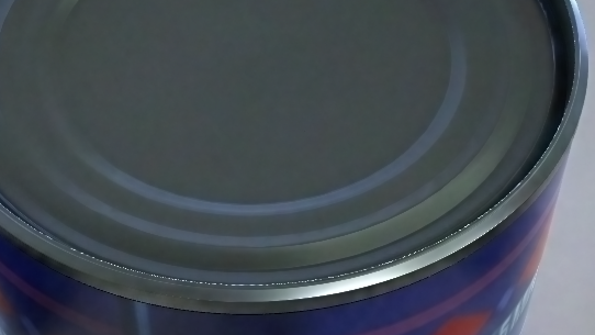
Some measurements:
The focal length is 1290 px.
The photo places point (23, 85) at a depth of 14.1 cm.
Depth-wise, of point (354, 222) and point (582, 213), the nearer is point (354, 222).
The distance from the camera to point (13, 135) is 13.6 cm.
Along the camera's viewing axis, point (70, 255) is 12.2 cm out.
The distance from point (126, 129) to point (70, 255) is 2.1 cm.
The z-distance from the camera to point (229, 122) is 14.0 cm.
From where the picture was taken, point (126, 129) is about 13.8 cm away.
